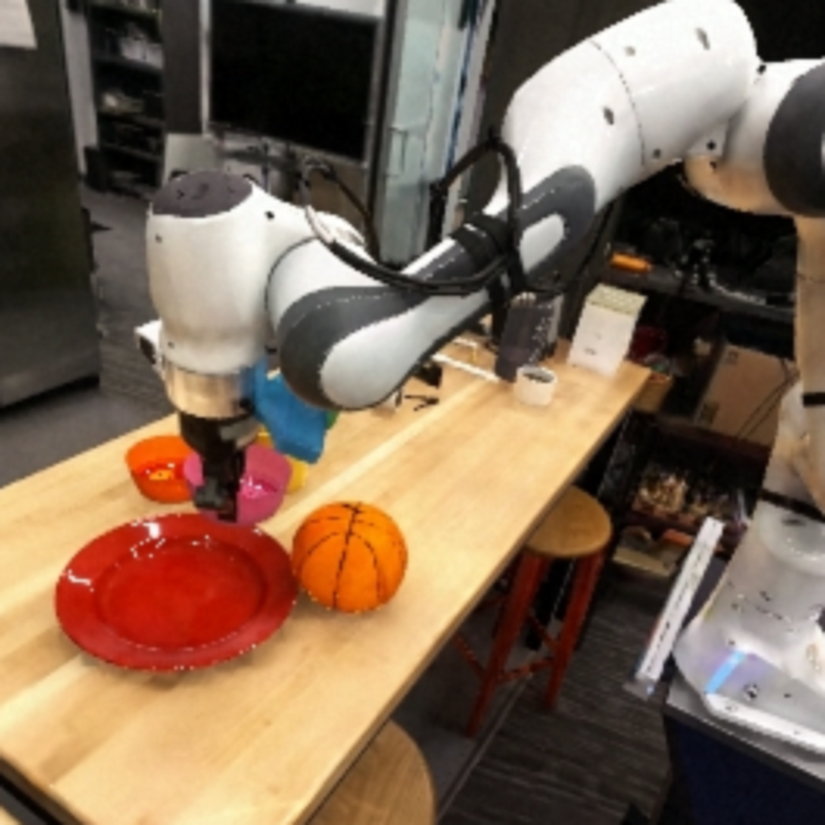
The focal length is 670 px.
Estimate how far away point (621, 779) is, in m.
1.806
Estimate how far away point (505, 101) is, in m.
1.754
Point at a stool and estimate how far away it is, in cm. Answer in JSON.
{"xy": [555, 537], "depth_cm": 155.1}
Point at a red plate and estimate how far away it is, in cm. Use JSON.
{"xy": [228, 574], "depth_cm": 81.3}
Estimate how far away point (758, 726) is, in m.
0.798
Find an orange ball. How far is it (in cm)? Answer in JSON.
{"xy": [365, 552], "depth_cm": 74.7}
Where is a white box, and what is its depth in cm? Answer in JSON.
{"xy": [608, 328], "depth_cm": 150.3}
